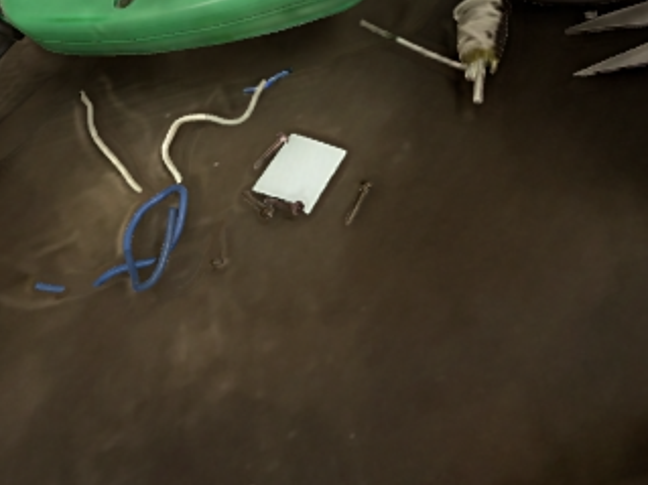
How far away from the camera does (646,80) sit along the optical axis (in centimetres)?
28.3

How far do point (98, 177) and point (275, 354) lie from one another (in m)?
0.15

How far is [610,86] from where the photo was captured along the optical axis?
0.29 meters

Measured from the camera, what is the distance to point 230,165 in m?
0.36

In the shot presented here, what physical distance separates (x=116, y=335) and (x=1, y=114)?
172 mm

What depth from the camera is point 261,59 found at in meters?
0.38

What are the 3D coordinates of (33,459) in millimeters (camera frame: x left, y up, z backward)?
(112, -85, -338)

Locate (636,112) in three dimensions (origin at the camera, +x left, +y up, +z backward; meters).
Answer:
(-0.132, 0.055, -0.280)

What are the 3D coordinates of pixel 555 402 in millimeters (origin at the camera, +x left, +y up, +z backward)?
(-81, -56, -246)

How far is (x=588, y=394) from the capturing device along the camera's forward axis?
242mm

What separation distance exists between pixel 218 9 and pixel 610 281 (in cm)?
18.9

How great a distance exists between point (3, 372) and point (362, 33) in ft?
0.75

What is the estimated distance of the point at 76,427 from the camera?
33.7cm

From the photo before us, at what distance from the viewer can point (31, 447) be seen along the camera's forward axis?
0.34 metres

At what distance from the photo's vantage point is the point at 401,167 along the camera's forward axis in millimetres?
321

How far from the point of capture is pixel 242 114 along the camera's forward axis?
0.37 m
